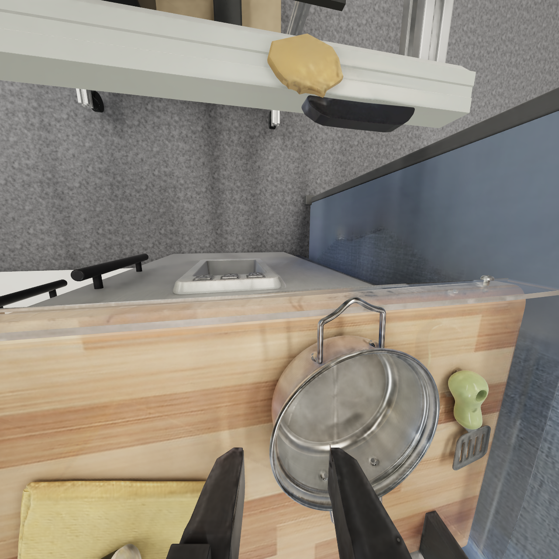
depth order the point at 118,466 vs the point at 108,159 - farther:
The point at 108,159
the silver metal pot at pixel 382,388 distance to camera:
15.1 cm
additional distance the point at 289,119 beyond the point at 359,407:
50.2 cm
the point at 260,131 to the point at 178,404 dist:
72.5 cm
